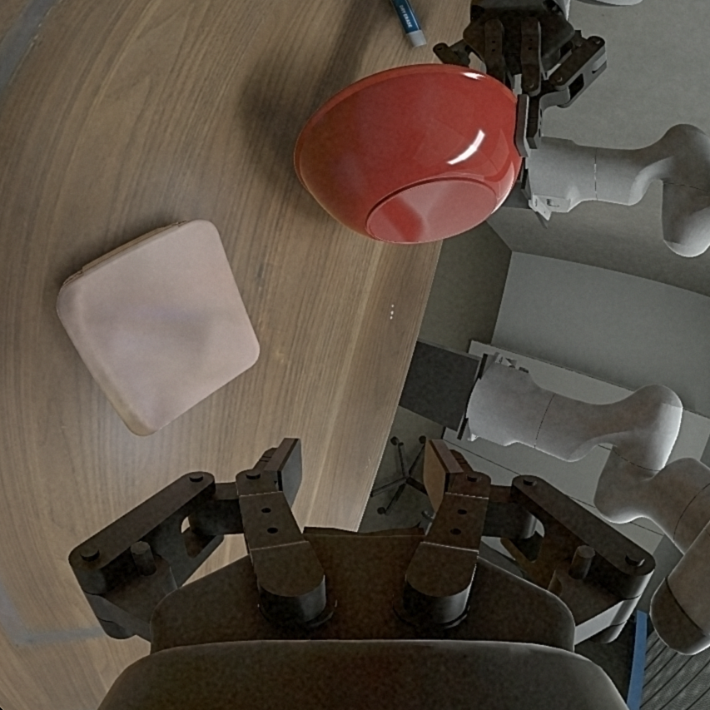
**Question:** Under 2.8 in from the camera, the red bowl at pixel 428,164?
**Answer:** No.

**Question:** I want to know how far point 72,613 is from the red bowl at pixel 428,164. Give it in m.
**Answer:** 0.450 m

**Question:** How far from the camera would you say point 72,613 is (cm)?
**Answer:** It's 17.9 cm away.

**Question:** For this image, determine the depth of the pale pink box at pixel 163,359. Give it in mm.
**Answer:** 169 mm, roughly.

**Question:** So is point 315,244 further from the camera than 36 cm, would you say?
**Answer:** No.

